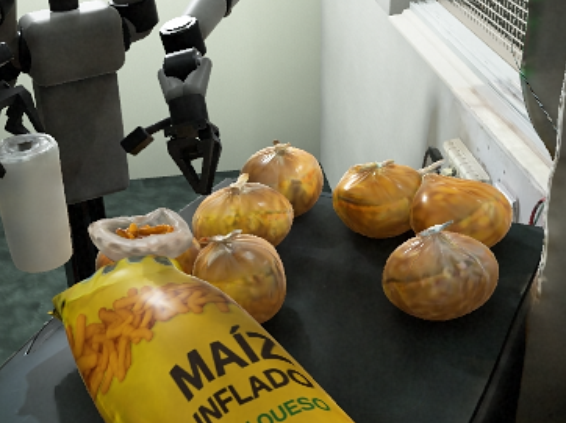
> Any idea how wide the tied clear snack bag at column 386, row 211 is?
roughly 13 cm
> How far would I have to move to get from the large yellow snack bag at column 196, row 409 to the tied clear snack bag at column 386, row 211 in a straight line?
About 59 cm.
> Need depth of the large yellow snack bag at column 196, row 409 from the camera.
Looks like 102 cm.
